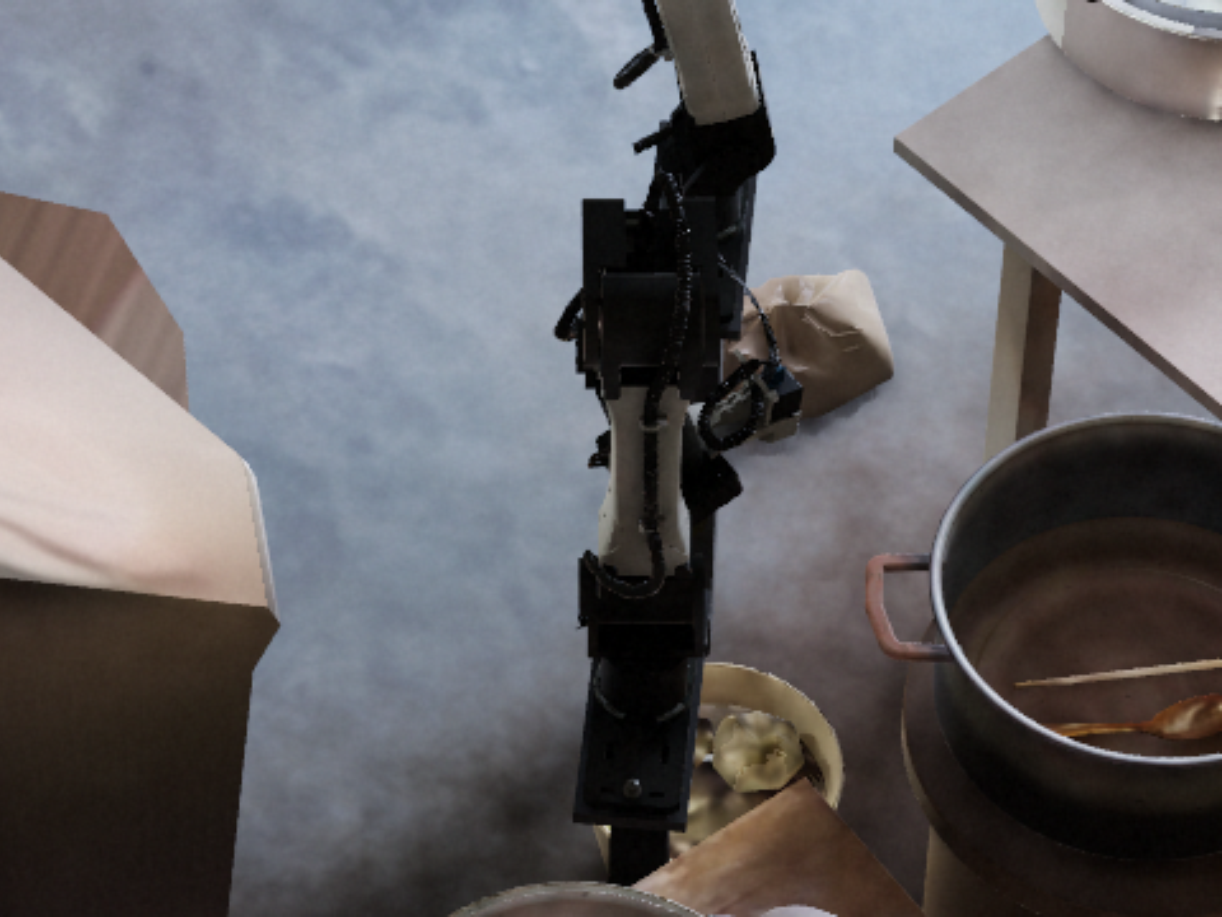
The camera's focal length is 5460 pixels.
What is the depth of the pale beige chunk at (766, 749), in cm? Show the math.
Actual span: about 7.2 cm
Edges: (713, 754), (801, 746)
Apparent span = sqrt((801 - 713)^2 + (754 - 746)^2) = 88 px
Depth = focal length * actual span / apparent span = 5460 * 7.2 / 88 = 446.7 cm
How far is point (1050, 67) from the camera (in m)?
4.310
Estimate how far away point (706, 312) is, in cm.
361.7
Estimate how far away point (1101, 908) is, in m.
3.878
